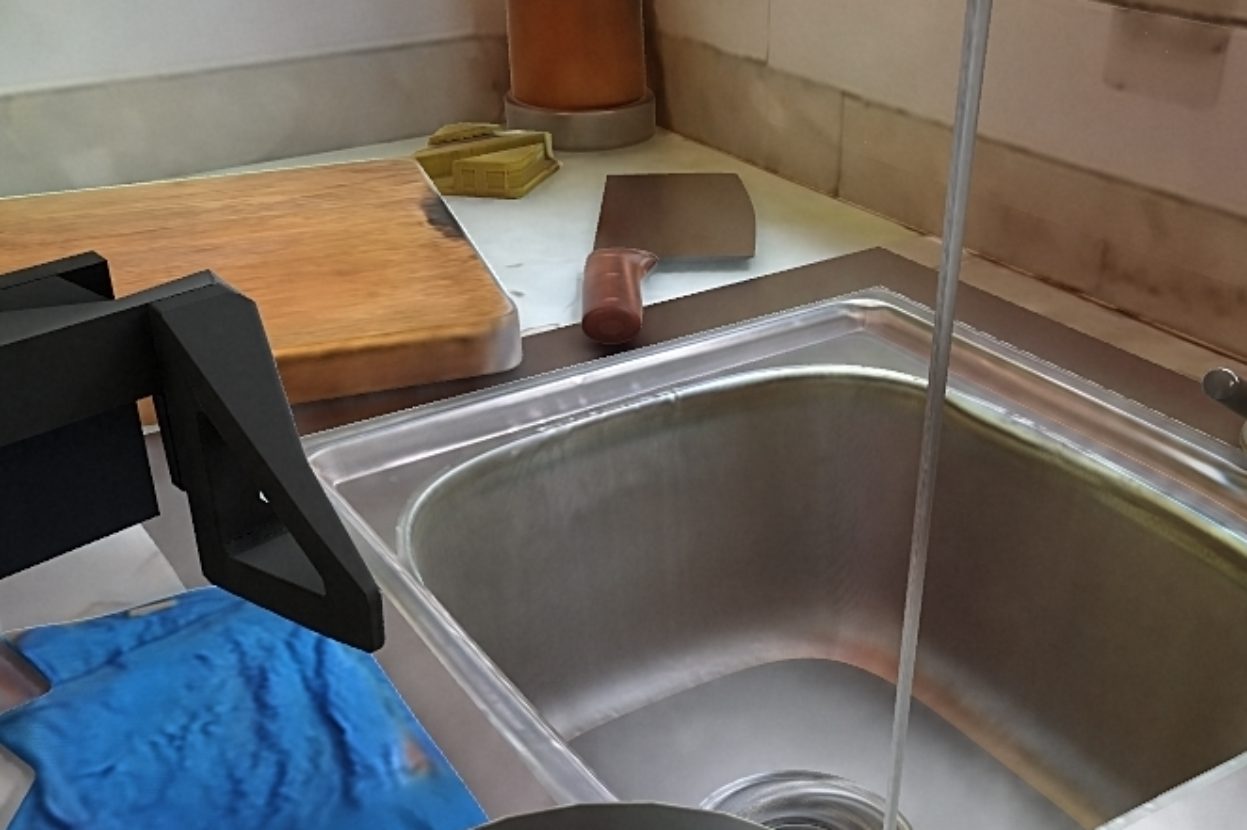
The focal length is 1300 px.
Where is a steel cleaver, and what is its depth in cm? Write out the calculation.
Position in the image: (682, 230)
Edges: (586, 258), (749, 258)
Span in pixels = 749 - 586 = 163 px
Actual span ≈ 9.4 cm
Depth = focal length * actual span / span in pixels = 1300 * 9.4 / 163 = 75.0 cm
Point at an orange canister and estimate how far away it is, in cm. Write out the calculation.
Position in the image: (564, 36)
Edges: (508, 58), (643, 58)
Span in pixels = 643 - 508 = 135 px
Actual span ≈ 10.0 cm
Depth = focal length * actual span / span in pixels = 1300 * 10.0 / 135 = 96.3 cm
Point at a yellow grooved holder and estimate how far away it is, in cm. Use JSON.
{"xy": [469, 157], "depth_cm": 90.9}
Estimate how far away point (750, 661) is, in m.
0.737
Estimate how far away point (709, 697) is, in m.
0.712
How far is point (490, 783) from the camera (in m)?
0.390
